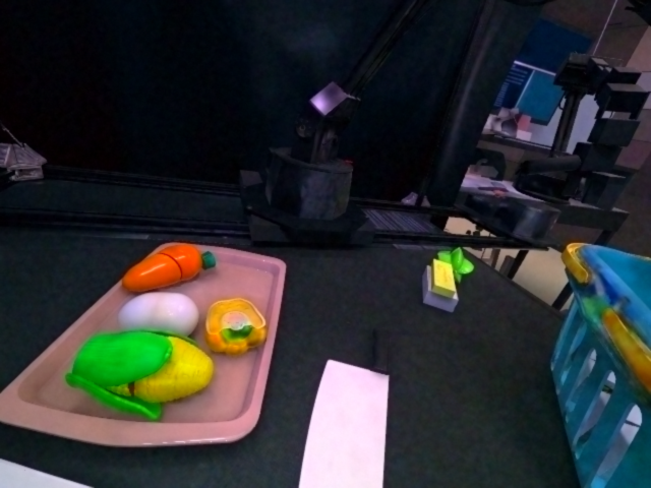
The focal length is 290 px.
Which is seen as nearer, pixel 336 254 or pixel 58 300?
pixel 58 300

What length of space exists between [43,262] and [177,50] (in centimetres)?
36.4

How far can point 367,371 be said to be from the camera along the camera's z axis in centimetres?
24.0

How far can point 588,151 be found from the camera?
445 millimetres

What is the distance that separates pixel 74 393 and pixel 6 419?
0.101 feet

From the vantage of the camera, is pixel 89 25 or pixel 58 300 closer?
pixel 58 300

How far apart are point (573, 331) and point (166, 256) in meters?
0.377

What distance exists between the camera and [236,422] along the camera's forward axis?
0.581 ft

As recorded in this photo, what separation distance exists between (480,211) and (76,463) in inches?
31.64

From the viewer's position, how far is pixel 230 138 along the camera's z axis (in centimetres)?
56.9

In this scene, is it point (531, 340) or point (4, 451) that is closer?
point (4, 451)

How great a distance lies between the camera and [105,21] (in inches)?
15.92

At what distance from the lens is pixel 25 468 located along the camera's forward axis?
12.4 centimetres

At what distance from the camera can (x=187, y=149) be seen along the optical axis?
54.7 cm

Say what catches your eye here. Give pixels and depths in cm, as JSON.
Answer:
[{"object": "yellow toy bell pepper", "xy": [225, 319], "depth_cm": 23.7}, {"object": "yellow block", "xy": [447, 289], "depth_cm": 33.9}, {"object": "toy cleaver", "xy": [337, 449], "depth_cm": 18.3}, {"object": "teal basket", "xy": [623, 343], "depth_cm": 15.0}, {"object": "toy food", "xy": [145, 278], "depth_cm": 26.4}]

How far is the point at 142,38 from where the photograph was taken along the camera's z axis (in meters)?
0.426

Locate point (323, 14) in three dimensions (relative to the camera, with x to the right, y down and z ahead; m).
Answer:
(-0.003, -0.439, 0.550)

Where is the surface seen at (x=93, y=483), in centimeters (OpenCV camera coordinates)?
(-12.1, 12.4, 14.9)
